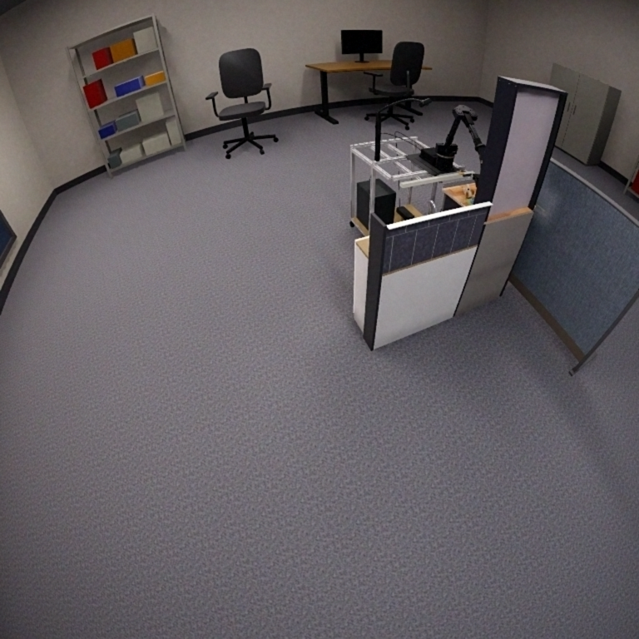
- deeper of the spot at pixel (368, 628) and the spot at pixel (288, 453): The spot at pixel (288, 453).
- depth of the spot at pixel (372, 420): 132.2cm.
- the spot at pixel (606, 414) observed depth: 117.9cm.
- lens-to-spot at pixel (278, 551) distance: 100.3cm.
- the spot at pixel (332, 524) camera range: 106.2cm.
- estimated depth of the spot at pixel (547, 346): 147.0cm.
